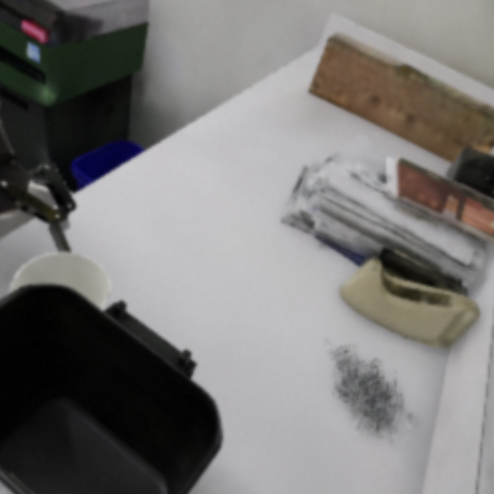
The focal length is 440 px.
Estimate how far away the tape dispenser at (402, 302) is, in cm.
61.8
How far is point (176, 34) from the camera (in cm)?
160.8
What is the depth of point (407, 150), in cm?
107.3
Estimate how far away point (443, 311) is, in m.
0.613
